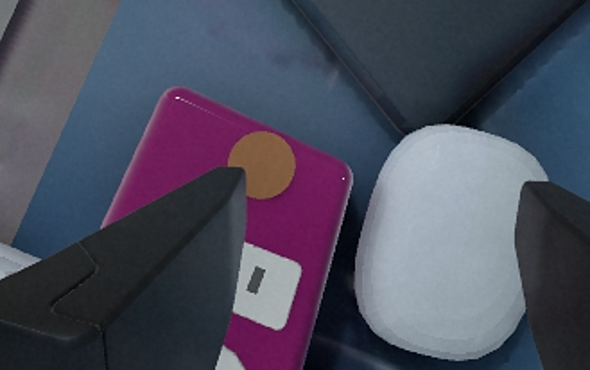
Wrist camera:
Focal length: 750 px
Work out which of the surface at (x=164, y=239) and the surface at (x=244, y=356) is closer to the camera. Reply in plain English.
It's the surface at (x=164, y=239).
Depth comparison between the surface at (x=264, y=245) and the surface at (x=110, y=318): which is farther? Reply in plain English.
It would be the surface at (x=264, y=245).
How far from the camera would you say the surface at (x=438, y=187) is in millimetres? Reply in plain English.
It's roughly 183 mm from the lens.
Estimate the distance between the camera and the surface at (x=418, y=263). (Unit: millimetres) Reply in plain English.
It's roughly 186 mm from the lens.
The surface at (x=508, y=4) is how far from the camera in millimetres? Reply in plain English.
About 201 mm from the camera.
